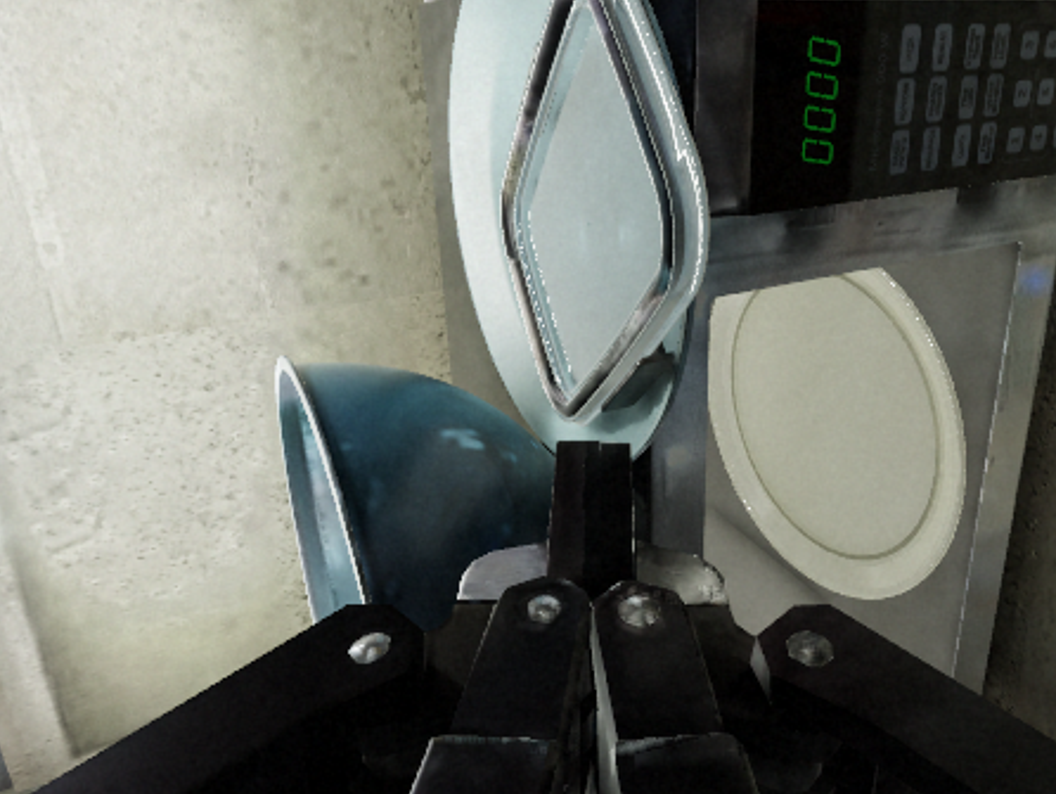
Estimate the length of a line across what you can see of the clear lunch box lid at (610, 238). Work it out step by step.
Real size ≈ 13.9 cm
Edge pixels: (551, 0), (648, 389)
Apparent size = √((648 − 551)² + (389 − 0)²) = 401 px
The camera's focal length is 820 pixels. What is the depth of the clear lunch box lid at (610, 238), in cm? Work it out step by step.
Distance = focal length × real size ÷ apparent size = 820 × 13.9 ÷ 401 = 28.4 cm
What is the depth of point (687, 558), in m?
0.11
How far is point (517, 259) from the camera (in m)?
0.39
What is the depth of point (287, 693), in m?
0.08
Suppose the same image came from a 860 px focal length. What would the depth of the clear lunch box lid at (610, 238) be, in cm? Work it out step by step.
Distance = focal length × real size ÷ apparent size = 860 × 13.9 ÷ 401 = 29.8 cm
